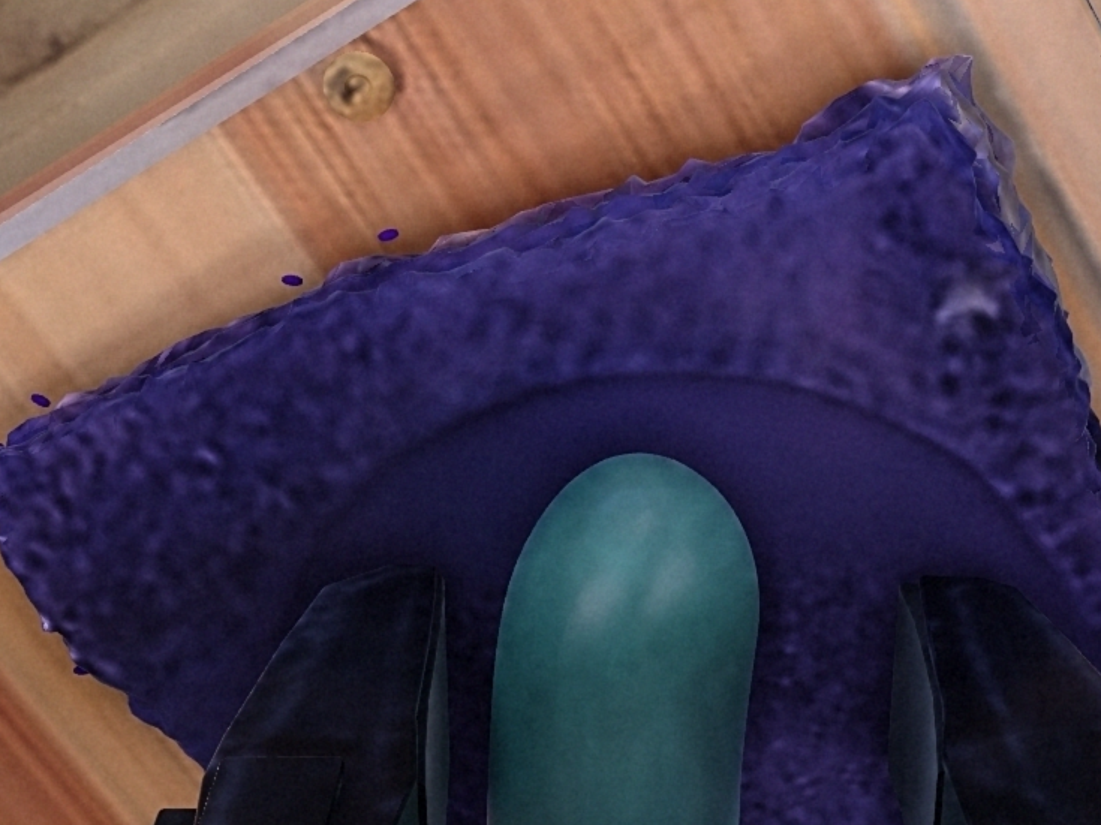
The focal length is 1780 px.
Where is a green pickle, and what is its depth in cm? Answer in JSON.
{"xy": [608, 761], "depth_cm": 15.8}
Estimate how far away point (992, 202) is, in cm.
16.2
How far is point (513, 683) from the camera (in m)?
0.161
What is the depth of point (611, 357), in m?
0.166
